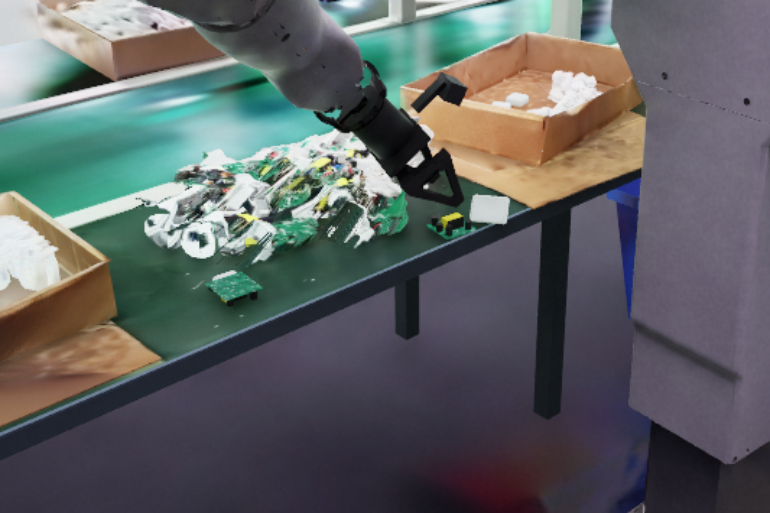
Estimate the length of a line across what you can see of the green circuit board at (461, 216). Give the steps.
True size ~ 10.3 cm
Edge pixels: (428, 226), (508, 204)
Apparent size = sqrt((508 - 428)**2 + (226 - 204)**2) = 83 px
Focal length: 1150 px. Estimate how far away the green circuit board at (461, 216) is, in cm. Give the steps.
Distance from the camera = focal length * true size / apparent size = 1150 * 10.3 / 83 = 142.7 cm
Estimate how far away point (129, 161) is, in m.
1.627
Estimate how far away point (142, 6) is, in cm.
208.9
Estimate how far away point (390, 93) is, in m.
1.908
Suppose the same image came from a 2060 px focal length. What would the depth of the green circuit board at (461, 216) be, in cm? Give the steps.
Distance from the camera = focal length * true size / apparent size = 2060 * 10.3 / 83 = 255.6 cm
